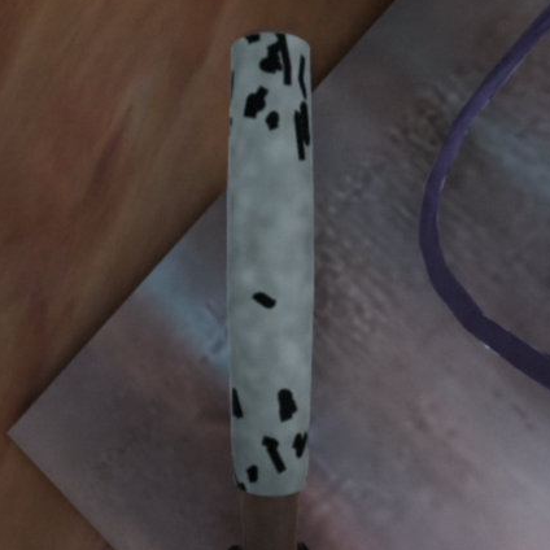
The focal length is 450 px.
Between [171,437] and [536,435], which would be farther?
[171,437]

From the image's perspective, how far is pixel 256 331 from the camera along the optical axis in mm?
142

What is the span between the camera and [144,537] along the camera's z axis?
0.218m

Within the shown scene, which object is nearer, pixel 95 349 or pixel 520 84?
pixel 520 84

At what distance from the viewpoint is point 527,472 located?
195 millimetres

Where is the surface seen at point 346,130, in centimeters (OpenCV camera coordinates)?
(3.2, -6.5, 20.8)

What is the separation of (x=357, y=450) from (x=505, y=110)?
16.4 centimetres

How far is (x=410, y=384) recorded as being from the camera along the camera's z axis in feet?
0.664

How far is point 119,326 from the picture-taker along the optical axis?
221 millimetres

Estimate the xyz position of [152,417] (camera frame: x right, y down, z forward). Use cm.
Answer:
(-6.2, 7.1, 21.8)

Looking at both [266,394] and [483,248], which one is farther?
[483,248]

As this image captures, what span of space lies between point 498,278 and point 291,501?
12.9cm

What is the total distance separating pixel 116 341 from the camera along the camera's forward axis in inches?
8.72

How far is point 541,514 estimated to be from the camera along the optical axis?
19.4 cm

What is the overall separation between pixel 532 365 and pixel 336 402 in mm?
128

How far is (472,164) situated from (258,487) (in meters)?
0.160

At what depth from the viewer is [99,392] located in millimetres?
222

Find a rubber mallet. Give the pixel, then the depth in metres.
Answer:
[261, 276], 0.141 metres
